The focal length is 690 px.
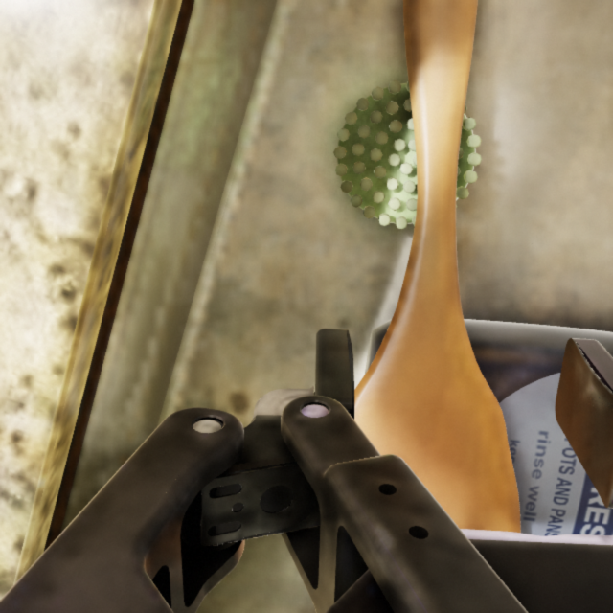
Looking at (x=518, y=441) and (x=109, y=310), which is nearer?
(x=518, y=441)

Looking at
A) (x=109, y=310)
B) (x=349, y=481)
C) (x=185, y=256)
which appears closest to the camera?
(x=349, y=481)

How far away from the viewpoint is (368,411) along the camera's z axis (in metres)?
0.28

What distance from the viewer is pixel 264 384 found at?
348 mm

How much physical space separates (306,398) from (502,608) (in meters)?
0.06

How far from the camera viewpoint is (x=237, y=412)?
35.3 cm

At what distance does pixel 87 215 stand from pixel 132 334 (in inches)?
2.54

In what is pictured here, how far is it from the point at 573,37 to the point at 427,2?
7.3 cm

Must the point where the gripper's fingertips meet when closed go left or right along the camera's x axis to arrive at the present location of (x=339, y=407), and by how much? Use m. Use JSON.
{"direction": "left", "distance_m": 0.030}

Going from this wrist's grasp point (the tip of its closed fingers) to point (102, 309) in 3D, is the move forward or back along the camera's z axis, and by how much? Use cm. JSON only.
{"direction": "forward", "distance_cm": 2.5}

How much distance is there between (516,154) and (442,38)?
69 millimetres

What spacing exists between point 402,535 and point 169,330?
0.22 m

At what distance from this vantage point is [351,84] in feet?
1.02

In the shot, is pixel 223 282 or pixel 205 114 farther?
pixel 223 282

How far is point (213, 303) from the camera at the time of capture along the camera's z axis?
0.34m

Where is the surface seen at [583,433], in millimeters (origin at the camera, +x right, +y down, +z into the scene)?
(60, 28, 149)

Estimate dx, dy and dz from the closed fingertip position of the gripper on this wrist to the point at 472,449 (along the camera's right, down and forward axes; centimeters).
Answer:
(3.2, 4.3, 10.7)

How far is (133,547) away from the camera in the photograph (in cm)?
8.9

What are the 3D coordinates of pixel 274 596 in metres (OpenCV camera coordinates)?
(-0.013, 0.116, 0.275)

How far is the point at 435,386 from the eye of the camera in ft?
0.91

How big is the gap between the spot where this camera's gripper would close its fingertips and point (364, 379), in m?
0.11

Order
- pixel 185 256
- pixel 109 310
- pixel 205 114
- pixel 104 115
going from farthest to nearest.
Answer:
pixel 109 310, pixel 185 256, pixel 205 114, pixel 104 115

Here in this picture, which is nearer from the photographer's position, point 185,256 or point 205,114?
point 205,114

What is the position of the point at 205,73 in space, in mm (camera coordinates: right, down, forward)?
(-31, -73, 214)

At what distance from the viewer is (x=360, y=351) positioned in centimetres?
34.1

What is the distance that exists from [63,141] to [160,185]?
3.8 centimetres

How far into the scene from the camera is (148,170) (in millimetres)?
296
